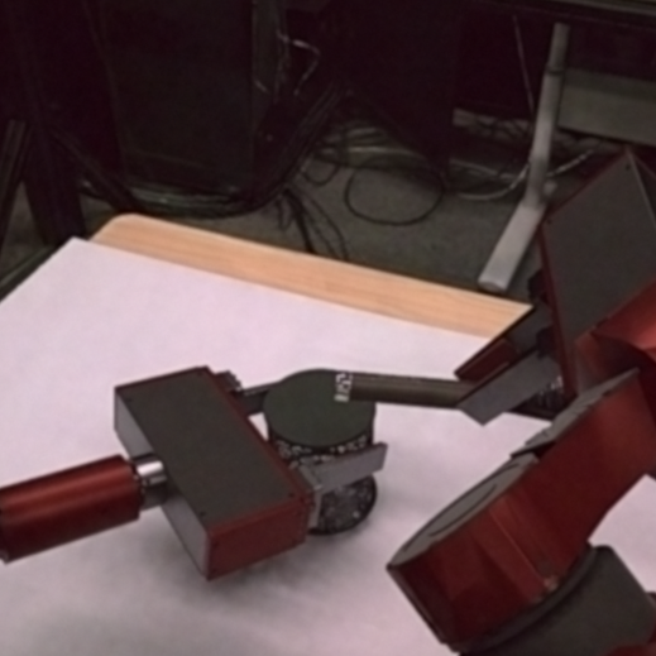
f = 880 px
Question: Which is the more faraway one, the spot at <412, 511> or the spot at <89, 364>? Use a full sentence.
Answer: From the camera's viewpoint, the farther of the spot at <412, 511> and the spot at <89, 364> is the spot at <89, 364>.

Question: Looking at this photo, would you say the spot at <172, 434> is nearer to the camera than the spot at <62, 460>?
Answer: Yes.

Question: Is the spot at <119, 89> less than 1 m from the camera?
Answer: No.

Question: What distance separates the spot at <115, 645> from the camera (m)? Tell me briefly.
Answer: The scene depth at the spot at <115, 645> is 0.623 m.

